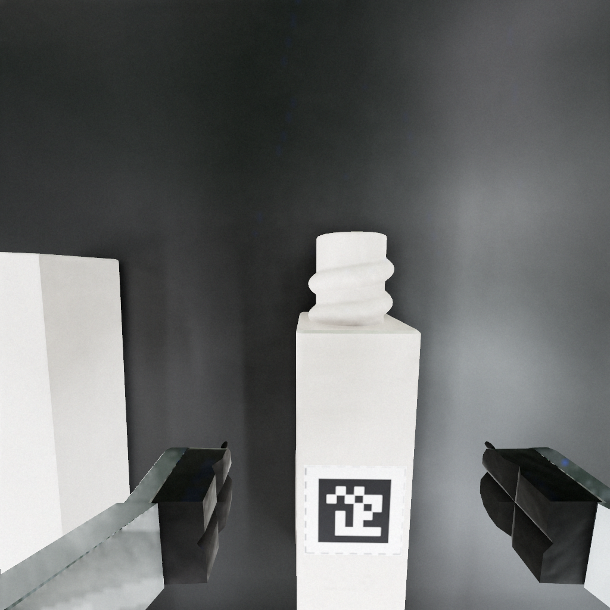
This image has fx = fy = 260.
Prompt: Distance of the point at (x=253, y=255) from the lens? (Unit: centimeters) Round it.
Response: 9 centimeters or so.

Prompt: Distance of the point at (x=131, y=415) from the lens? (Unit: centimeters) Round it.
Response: 10 centimeters or so.

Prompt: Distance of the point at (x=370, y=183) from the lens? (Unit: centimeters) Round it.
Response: 9 centimeters or so.

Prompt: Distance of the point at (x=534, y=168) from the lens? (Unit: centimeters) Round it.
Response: 9 centimeters or so.

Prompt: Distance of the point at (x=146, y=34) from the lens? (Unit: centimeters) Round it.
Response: 8 centimeters or so.

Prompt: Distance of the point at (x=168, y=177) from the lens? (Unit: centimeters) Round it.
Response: 9 centimeters or so.

